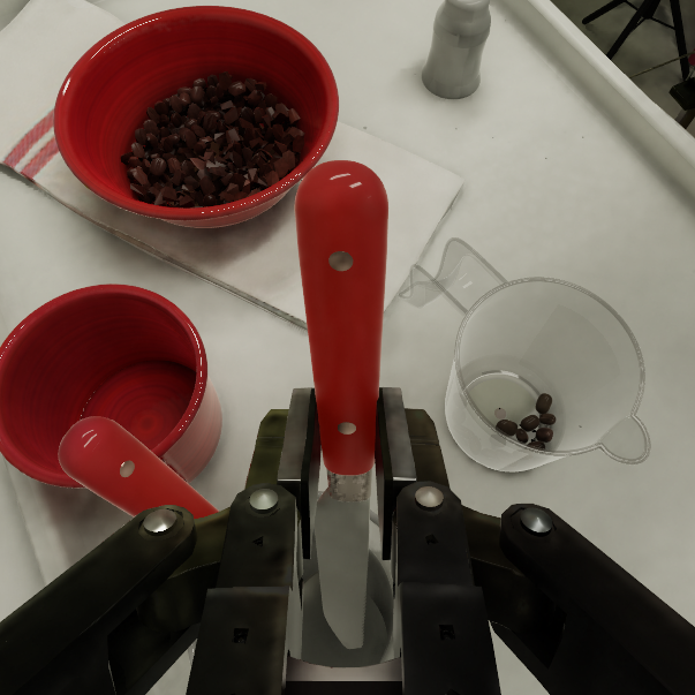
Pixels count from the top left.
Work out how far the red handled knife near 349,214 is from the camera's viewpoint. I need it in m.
0.105
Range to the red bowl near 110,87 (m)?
0.371
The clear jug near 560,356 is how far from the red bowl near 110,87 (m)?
0.316
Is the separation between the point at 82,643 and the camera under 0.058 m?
no
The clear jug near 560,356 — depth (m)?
0.315
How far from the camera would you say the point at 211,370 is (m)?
0.345
